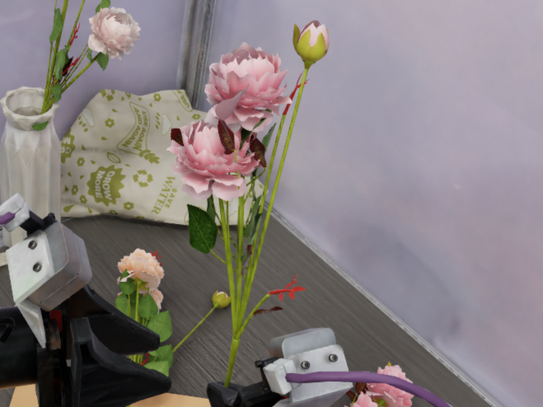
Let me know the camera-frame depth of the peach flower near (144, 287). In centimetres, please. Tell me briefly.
Its depth is about 112.6 centimeters.
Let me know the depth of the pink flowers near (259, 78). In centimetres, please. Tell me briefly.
Its depth is about 57.1 centimeters.
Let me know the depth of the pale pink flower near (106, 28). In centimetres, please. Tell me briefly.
Its depth is about 98.0 centimeters.
